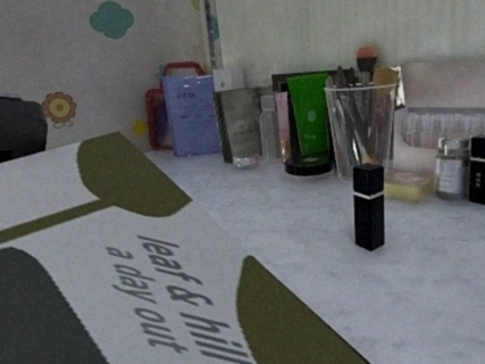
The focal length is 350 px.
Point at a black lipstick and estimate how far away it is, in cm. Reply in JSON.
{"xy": [373, 225], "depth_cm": 31.4}
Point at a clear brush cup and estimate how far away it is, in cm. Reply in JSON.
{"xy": [369, 108], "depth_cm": 46.0}
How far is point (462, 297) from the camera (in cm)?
25.0
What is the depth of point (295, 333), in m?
0.163
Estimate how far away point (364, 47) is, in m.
0.524
